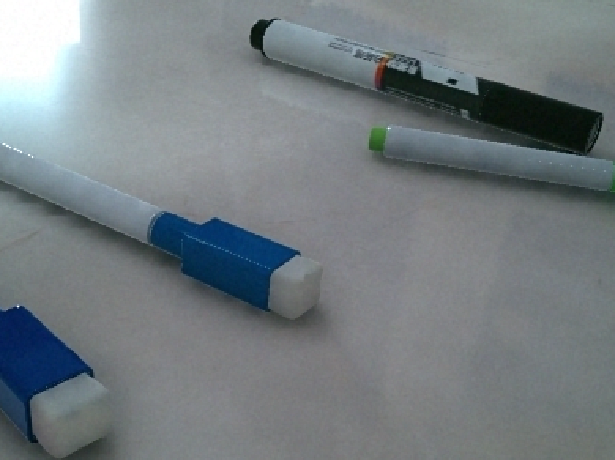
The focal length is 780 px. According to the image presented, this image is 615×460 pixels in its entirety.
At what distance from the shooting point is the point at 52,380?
0.13 metres

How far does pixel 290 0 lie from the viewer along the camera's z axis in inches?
17.13

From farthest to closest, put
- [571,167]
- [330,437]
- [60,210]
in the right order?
[571,167]
[60,210]
[330,437]

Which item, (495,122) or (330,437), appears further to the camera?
(495,122)

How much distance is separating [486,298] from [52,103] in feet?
0.54

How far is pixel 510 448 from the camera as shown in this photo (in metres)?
0.14

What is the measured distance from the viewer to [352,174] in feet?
0.78

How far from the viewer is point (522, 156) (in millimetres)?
239

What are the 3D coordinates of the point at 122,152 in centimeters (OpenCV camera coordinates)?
(-5.7, -2.4, 23.6)

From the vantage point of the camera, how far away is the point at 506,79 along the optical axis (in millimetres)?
339

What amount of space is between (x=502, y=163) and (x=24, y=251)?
142 mm

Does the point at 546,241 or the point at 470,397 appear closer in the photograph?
the point at 470,397

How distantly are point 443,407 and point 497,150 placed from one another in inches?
4.47

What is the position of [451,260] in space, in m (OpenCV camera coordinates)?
(0.036, 0.008, 0.197)

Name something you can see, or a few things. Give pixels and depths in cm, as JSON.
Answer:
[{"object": "dark blue pen cap", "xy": [10, 364], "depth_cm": 12.9}]

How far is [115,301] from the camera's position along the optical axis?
0.17m

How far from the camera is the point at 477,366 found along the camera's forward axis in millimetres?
161

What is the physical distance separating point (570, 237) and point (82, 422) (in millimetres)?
144
